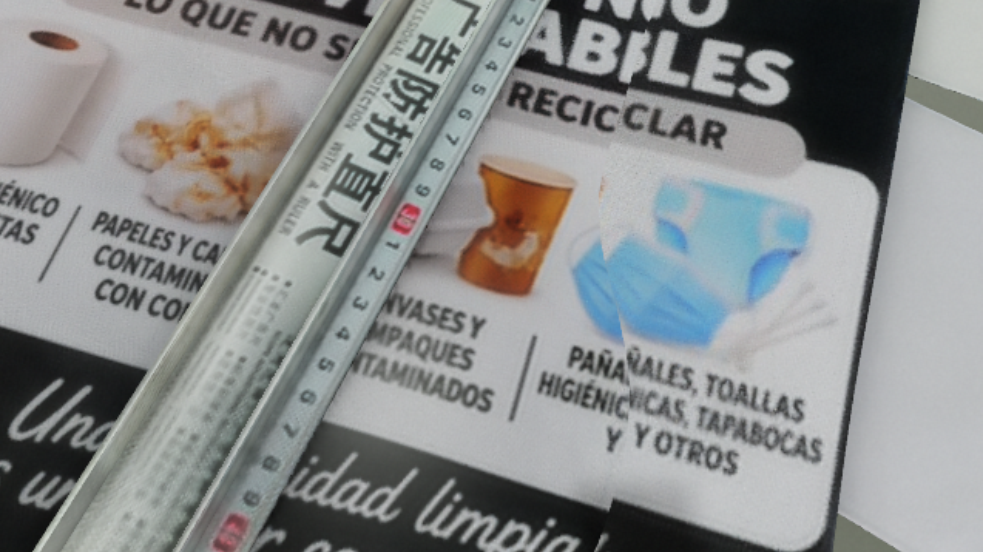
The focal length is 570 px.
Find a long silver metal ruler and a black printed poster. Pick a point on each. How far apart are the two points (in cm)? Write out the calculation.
Long silver metal ruler: pixel (218, 387), depth ~ 16.0 cm
Black printed poster: pixel (760, 224), depth ~ 17.7 cm
Gap in the image plane ~ 16.7 cm
Depth gap = 17.7 - 16.0 = 1.7 cm
Straight-line distance = sqrt(gap in the image plane**2 + depth gap**2) = sqrt(16.7**2 + 1.7**2) = 16.8 cm
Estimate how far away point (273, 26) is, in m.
0.194
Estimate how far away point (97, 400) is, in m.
0.161
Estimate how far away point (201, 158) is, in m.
0.181
